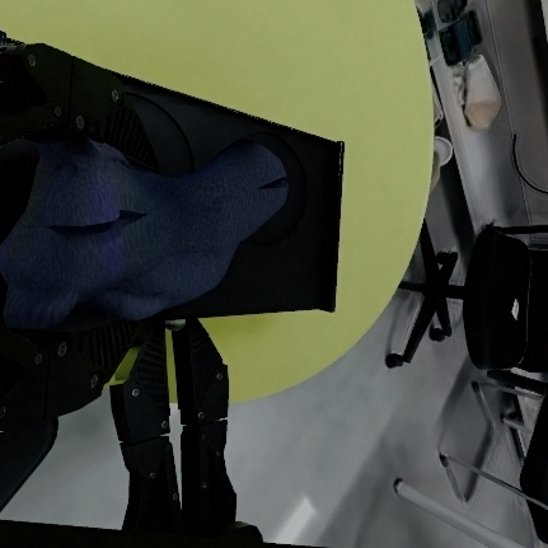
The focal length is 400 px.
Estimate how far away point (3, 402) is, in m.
0.105
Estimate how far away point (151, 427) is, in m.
0.244
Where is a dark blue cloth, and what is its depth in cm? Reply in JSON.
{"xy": [116, 263], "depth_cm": 15.1}
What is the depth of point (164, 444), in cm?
24.5
